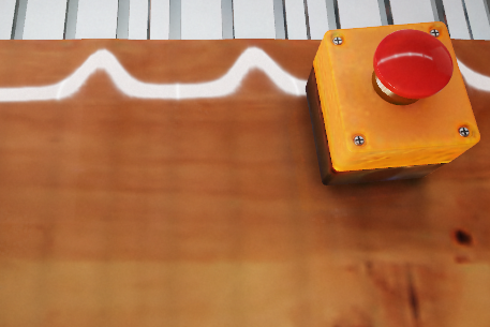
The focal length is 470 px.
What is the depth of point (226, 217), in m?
0.305
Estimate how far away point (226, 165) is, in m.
0.317
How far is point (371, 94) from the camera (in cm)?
26.1
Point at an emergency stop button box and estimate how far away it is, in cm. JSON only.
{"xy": [392, 108], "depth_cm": 25.8}
